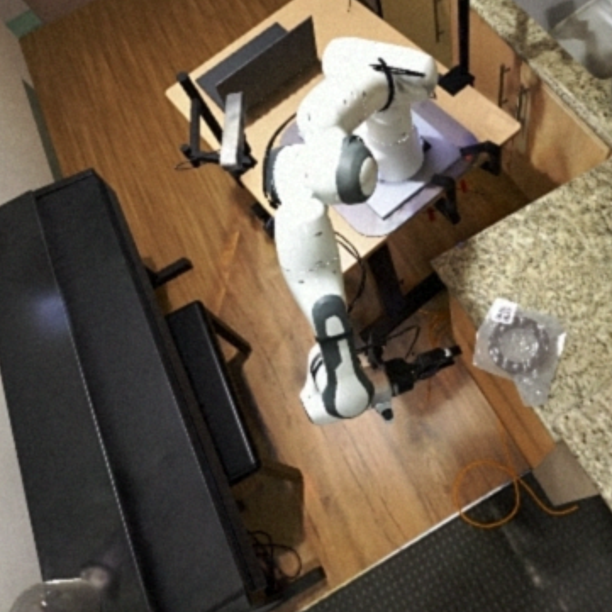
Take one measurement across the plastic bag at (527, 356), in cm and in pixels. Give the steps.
Actual span ≈ 17.6 cm
Edges: (476, 340), (555, 365)
Apparent span = √((555 - 476)² + (365 - 340)²) = 83 px
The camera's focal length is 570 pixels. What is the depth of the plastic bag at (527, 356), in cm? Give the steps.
Distance = focal length × actual span / apparent span = 570 × 17.6 / 83 = 120.9 cm
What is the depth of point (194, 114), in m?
1.353
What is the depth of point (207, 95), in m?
1.795
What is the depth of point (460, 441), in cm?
203.1
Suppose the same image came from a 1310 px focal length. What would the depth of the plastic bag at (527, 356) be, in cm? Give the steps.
Distance = focal length × actual span / apparent span = 1310 × 17.6 / 83 = 277.8 cm
